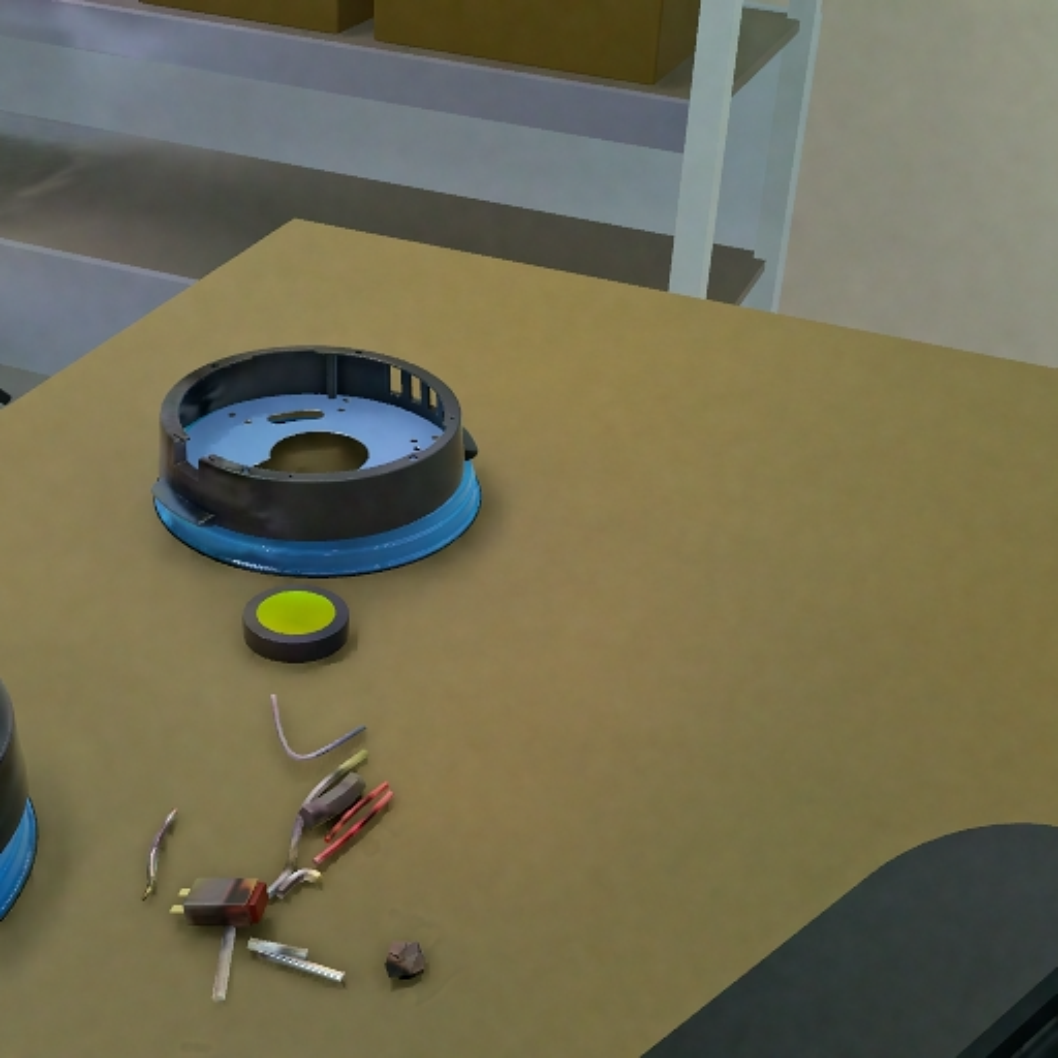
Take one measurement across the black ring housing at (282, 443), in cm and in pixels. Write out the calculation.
Real size ≈ 23.0 cm
Opposite edges: (159, 443), (474, 443)
Size in the image = 474 − 159 = 315 px
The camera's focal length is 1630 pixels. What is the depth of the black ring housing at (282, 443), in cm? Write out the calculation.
Distance from the camera = focal length × real size / size in the image = 1630 × 23.0 / 315 = 119.0 cm
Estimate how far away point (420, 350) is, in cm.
144.2
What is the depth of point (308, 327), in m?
1.470
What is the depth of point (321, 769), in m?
0.939
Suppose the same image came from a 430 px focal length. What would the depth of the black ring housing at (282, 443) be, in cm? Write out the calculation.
Distance from the camera = focal length × real size / size in the image = 430 × 23.0 / 315 = 31.4 cm
